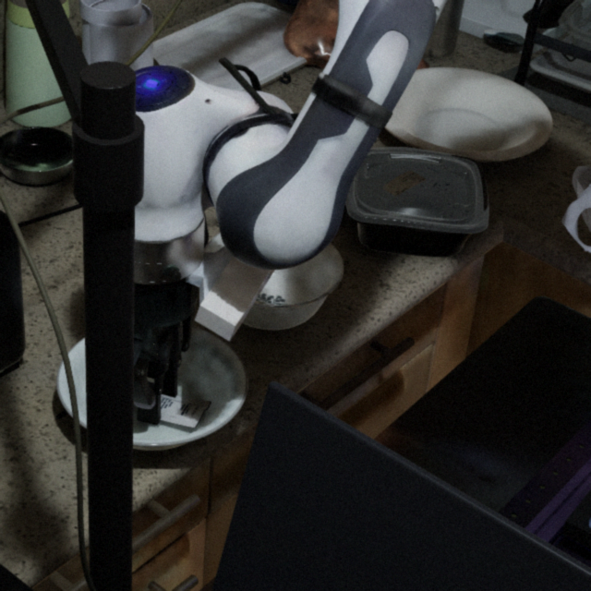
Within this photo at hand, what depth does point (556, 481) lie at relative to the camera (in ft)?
4.501

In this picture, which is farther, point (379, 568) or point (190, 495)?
point (190, 495)

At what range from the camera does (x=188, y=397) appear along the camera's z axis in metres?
1.426

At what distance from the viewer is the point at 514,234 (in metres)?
1.712

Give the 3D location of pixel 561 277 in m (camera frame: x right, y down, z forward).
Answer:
(0.318, -0.021, 1.722)

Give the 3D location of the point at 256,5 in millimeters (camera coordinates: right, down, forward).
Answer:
(-56, -418, 2076)

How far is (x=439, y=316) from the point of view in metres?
1.760

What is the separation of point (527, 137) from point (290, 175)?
29.29 inches

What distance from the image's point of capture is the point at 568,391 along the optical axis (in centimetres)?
149.7

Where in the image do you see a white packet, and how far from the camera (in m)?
(193,407), 1.397 m

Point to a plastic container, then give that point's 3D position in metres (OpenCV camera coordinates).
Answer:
(408,236), at (0.127, -0.066, 1.622)

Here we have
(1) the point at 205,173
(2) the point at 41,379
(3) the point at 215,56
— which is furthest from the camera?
(3) the point at 215,56

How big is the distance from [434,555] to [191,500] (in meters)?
0.532

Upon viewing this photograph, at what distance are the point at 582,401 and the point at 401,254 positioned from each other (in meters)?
0.287

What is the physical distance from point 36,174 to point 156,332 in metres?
0.446

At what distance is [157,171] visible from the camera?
1.189m

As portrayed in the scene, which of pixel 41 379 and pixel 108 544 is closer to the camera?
pixel 108 544

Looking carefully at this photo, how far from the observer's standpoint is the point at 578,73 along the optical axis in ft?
6.473

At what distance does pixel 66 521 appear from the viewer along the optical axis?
4.234 ft
